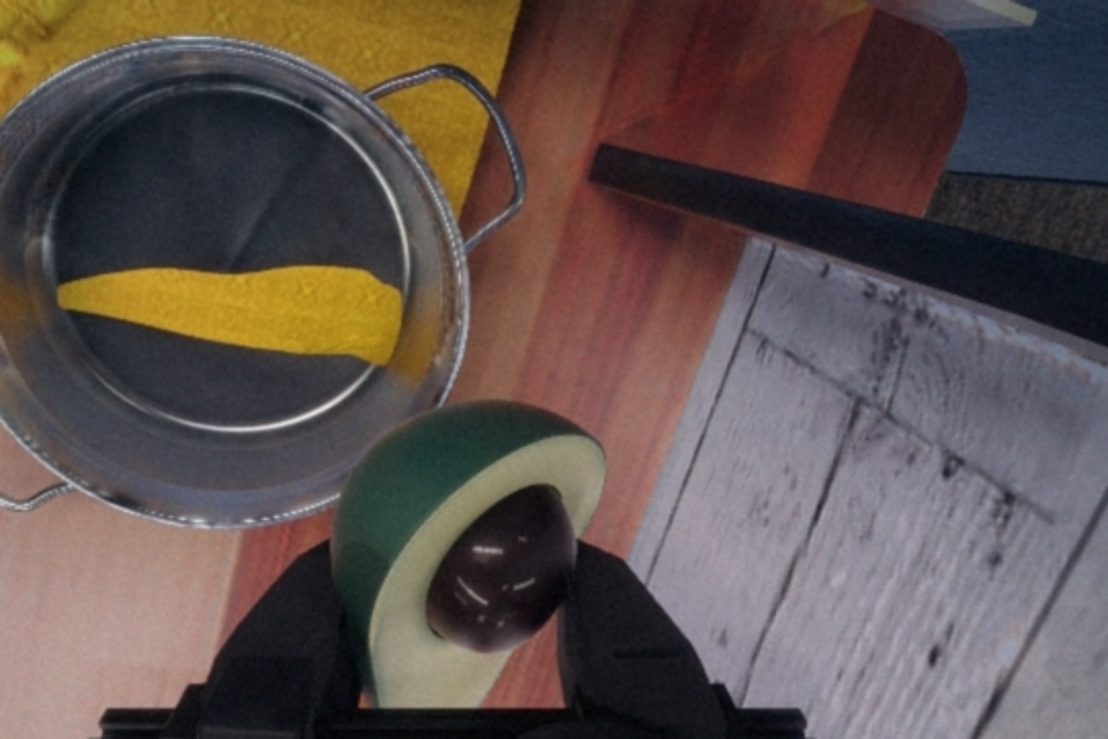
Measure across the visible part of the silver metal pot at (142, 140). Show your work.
Real size ≈ 9.8 cm
Edge pixels: (191, 528), (251, 41)
Size in pixels = sqrt((251 - 191)^2 + (528 - 41)^2) = 491 px
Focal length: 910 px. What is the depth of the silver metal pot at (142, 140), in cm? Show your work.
Distance from the camera = focal length * real size / size in pixels = 910 * 9.8 / 491 = 18.2 cm
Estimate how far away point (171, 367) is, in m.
0.210
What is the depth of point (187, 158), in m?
0.194
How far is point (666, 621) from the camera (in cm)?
13.8
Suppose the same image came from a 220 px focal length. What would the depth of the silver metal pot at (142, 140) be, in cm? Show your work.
Distance from the camera = focal length * real size / size in pixels = 220 * 9.8 / 491 = 4.4 cm
